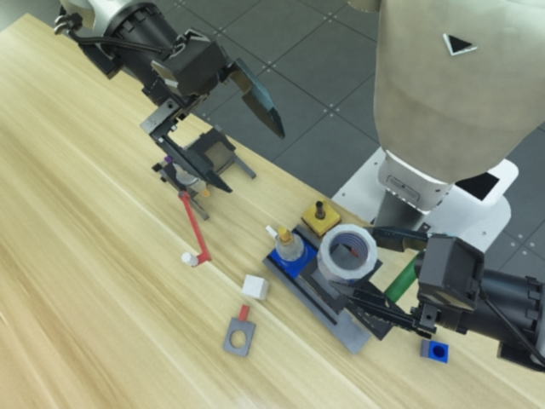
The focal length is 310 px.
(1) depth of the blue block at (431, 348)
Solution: It's roughly 41.7 cm from the lens.
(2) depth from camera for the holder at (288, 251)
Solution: 46.5 cm or so.
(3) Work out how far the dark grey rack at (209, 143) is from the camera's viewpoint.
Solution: About 56.3 cm.
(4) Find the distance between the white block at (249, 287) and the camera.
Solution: That's 49.9 cm.
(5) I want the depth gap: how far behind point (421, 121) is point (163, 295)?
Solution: 18.5 cm behind.
